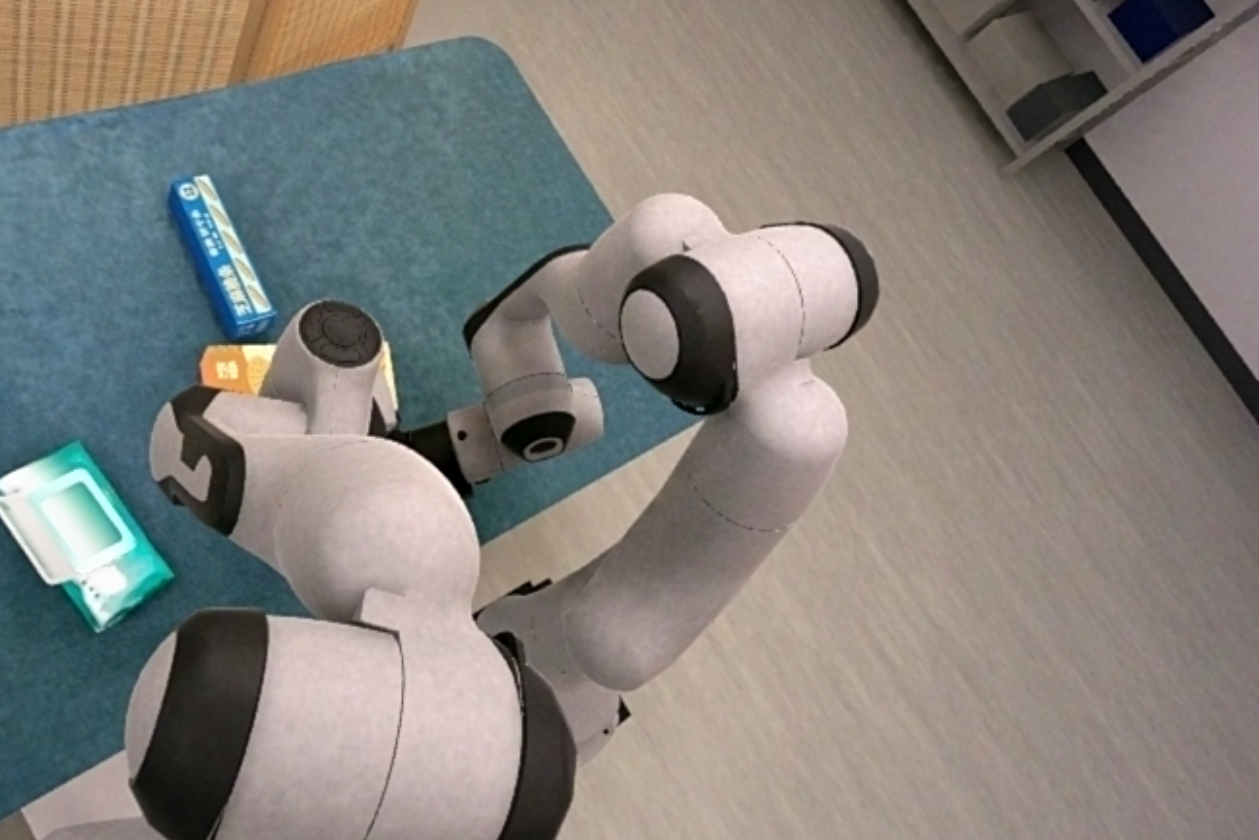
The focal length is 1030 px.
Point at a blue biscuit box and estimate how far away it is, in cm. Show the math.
Pixel: (233, 286)
Endpoints: (184, 180), (257, 333)
Size in the image = √((257 - 184)² + (333 - 180)²) = 170 px
Physical size ≈ 21.3 cm
Distance from the camera = focal length · physical size / size in the image = 1030 · 21.3 / 170 = 129.1 cm
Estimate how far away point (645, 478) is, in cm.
242.9
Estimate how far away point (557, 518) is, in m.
2.283
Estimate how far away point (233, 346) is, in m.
1.236
